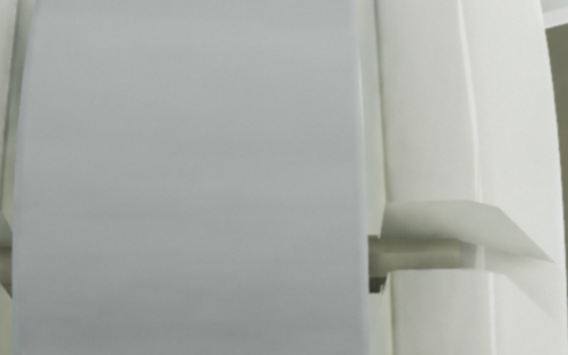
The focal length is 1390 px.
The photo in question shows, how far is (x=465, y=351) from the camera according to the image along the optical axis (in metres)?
0.08

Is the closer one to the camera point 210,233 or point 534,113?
point 210,233

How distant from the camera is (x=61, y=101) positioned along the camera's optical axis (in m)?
0.07

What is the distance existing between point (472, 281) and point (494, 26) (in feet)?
0.07

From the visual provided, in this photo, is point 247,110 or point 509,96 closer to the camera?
point 247,110

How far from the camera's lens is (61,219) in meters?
0.07

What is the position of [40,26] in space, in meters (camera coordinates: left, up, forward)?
(0.013, 0.008, 0.076)

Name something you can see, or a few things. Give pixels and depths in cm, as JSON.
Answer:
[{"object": "tape roll", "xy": [245, 123], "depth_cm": 7.2}]

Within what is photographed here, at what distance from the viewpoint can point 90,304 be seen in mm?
70

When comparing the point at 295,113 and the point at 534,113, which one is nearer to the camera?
the point at 295,113

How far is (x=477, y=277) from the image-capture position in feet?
0.27

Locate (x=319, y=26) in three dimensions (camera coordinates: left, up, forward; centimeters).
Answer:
(-0.2, 0.8, 7.5)

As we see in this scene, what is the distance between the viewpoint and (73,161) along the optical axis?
7.1 centimetres

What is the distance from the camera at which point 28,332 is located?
0.230ft

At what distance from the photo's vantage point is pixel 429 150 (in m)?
0.09
